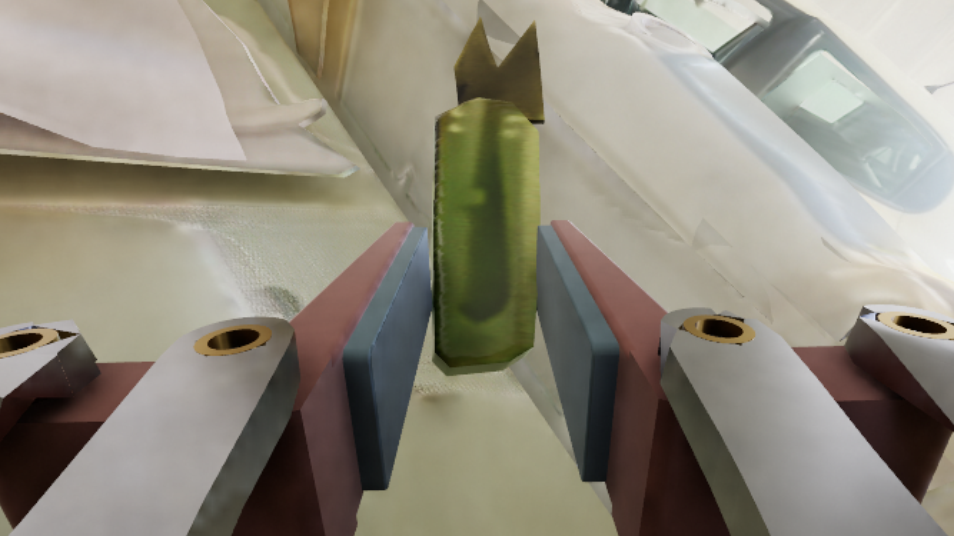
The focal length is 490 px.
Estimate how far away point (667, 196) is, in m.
0.222
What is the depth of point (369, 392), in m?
0.054
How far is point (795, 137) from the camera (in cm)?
23.0
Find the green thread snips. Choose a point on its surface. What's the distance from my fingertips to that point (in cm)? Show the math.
Where the fingertips would meet: pixel (483, 269), depth ≈ 10.9 cm
Green thread snips: pixel (507, 106), depth ≈ 13.0 cm
Forward = object depth - fingertip depth = 13.0 - 10.9 = 2.1 cm
Right of the fingertips ≈ 0.5 cm
Down from the fingertips ≈ -4.5 cm
Total distance = √(forward² + right² + down²) = √(2.1² + 0.5² + (-4.5)²) = 5.0 cm
